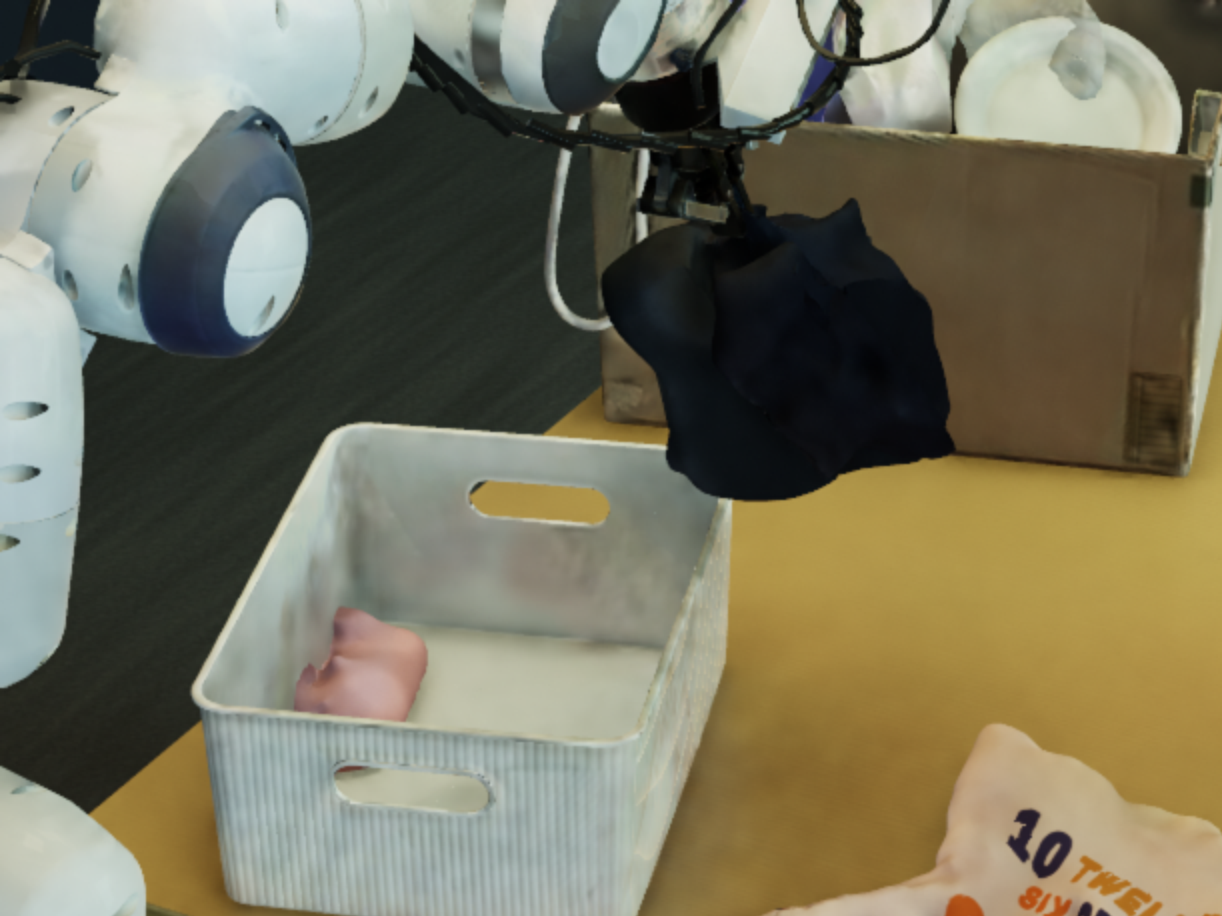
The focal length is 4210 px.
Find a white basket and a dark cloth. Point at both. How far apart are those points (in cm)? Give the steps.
White basket: pixel (517, 767), depth ≈ 262.4 cm
Dark cloth: pixel (839, 361), depth ≈ 262.1 cm
Offset across the image ≈ 32.3 cm
Depth offset = 262.4 - 262.1 = 0.3 cm
Distance = √(offset across the image² + depth offset²) = √(32.3² + 0.3²) = 32.3 cm
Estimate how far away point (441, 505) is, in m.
2.970
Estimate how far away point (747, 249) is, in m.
2.611
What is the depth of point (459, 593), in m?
3.005
